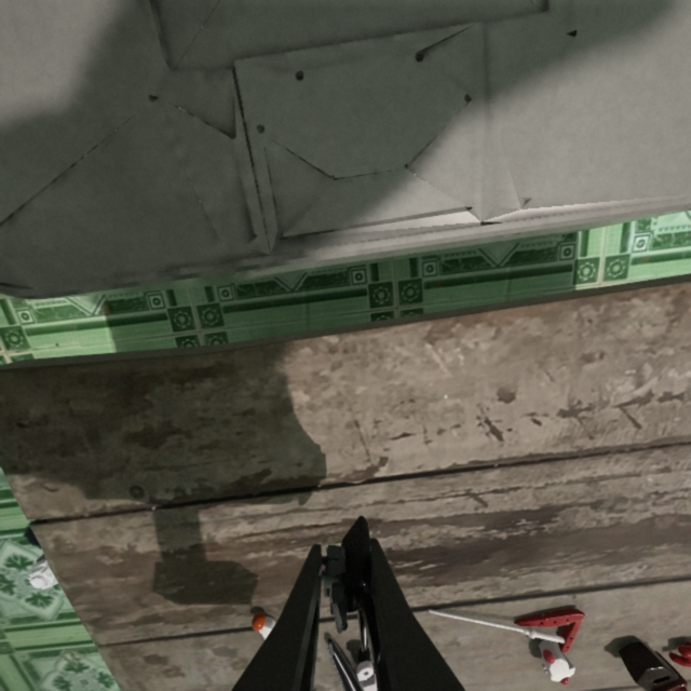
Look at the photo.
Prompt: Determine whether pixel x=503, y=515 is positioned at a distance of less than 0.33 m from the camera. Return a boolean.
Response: True

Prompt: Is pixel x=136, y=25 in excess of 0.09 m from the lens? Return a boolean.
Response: True

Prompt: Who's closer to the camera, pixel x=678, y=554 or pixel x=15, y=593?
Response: pixel x=678, y=554

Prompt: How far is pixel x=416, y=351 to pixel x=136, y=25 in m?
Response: 0.205

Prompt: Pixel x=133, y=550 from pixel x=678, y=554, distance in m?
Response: 0.314

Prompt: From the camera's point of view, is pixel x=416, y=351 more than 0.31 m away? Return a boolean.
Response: False

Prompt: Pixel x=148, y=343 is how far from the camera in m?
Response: 0.419

